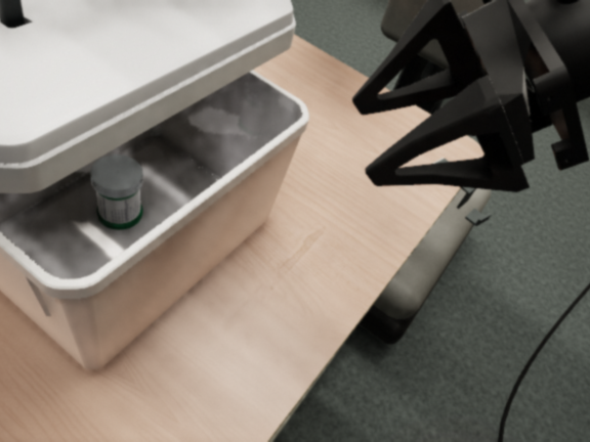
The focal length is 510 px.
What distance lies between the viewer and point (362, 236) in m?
0.499

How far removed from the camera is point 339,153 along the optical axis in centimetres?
57.1

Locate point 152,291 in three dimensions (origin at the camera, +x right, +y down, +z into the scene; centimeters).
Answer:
(-9.8, 4.8, 34.5)

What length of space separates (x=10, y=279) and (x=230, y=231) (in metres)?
0.160

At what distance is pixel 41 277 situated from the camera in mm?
258

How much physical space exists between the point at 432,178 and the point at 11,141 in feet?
0.674

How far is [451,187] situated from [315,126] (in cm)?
16.9

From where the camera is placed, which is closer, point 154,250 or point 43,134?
point 43,134

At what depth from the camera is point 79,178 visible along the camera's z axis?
463 mm

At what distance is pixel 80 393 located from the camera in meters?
0.351

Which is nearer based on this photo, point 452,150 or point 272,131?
point 272,131

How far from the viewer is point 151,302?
35.8 cm

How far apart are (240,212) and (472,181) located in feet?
0.617

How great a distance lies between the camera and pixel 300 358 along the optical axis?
403 millimetres

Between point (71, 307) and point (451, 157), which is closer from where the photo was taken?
point (71, 307)

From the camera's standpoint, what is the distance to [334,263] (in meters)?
0.471

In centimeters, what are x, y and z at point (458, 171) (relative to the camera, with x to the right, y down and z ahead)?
(8.6, -2.6, 27.0)
